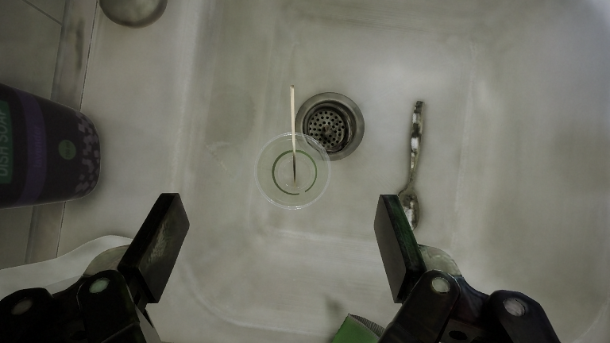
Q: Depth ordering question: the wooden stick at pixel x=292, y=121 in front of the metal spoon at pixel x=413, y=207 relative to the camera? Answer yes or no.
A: yes
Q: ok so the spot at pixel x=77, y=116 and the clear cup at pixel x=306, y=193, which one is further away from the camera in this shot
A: the clear cup at pixel x=306, y=193
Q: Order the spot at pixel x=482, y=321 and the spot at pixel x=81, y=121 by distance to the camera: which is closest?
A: the spot at pixel x=482, y=321
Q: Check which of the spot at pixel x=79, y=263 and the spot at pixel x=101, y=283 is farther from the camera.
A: the spot at pixel x=79, y=263
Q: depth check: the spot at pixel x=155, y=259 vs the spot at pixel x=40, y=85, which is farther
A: the spot at pixel x=40, y=85
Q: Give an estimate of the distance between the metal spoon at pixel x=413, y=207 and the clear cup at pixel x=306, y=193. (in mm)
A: ~178 millimeters
